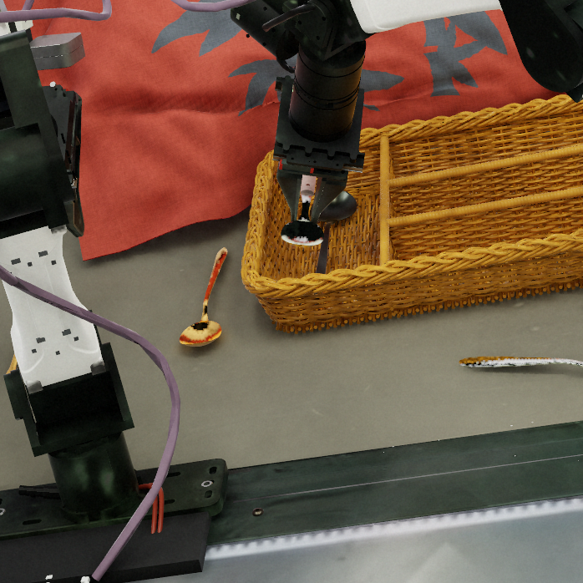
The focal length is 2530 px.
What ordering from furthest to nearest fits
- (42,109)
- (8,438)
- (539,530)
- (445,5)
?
1. (8,438)
2. (445,5)
3. (539,530)
4. (42,109)

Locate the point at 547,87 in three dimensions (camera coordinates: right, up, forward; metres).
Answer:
(0.198, 0.158, 1.951)

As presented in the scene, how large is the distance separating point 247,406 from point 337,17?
1.113 ft

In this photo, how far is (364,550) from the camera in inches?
75.43

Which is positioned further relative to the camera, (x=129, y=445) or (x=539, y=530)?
(x=129, y=445)

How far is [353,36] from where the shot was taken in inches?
82.56

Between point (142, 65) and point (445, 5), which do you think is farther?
point (142, 65)

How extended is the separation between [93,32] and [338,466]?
2.133 ft

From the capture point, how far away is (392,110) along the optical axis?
2465 mm

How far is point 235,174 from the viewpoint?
2.46m

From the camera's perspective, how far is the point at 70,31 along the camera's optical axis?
249.7 centimetres

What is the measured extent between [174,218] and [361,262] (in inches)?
8.28

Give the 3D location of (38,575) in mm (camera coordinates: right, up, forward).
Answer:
(-196, -220, 1963)

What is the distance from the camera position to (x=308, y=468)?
6.692 ft

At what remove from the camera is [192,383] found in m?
2.21

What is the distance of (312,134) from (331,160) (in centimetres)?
2.8

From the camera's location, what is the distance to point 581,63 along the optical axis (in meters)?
1.91
